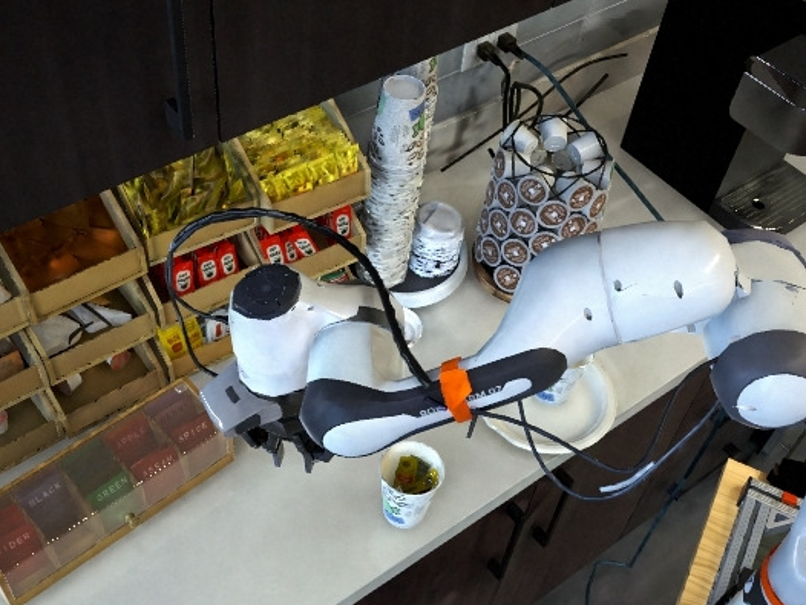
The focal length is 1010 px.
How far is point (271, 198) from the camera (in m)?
1.376
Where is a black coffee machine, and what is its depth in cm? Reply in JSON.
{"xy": [699, 103], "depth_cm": 176.6}
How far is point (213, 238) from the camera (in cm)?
137.8
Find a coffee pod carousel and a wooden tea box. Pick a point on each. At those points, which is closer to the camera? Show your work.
Coffee pod carousel: pixel (520, 184), depth ≈ 152.5 cm
Wooden tea box: pixel (91, 503), depth ≈ 130.4 cm
Depths: 130.4 < 152.5
Closer to the camera: wooden tea box
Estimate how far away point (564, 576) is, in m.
2.179
